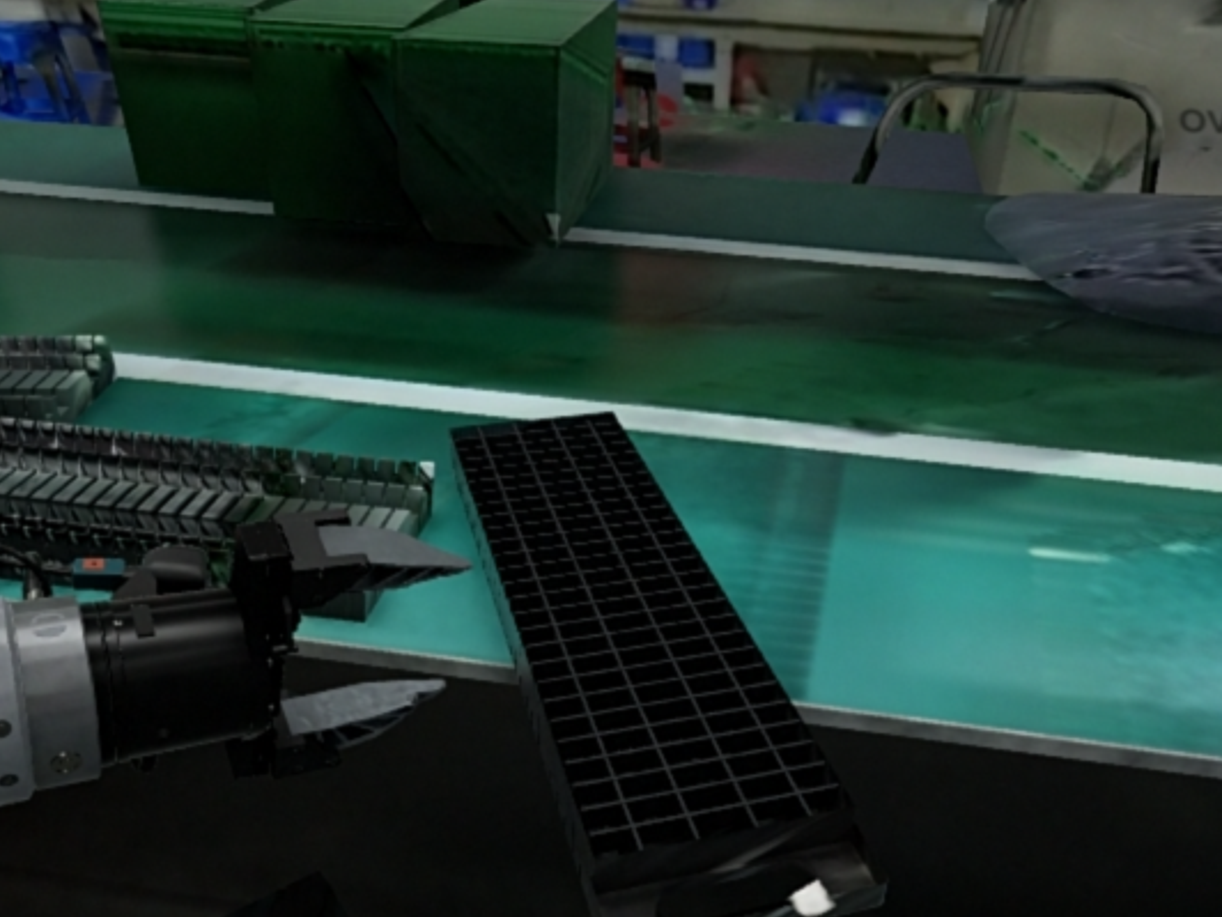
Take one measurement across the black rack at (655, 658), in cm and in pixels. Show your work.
Real span ≈ 13.2 cm
Opposite edges: (528, 709), (752, 639)
Apparent span = √((752 - 528)² + (709 - 639)²) = 235 px
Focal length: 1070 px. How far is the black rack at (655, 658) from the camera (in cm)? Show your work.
Distance from the camera = focal length × real span / apparent span = 1070 × 13.2 / 235 = 60.1 cm
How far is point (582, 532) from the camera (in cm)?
67.6
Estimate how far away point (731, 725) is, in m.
0.546
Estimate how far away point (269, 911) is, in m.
1.175
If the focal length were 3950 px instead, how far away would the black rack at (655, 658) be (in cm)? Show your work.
Distance from the camera = focal length × real span / apparent span = 3950 × 13.2 / 235 = 221.9 cm
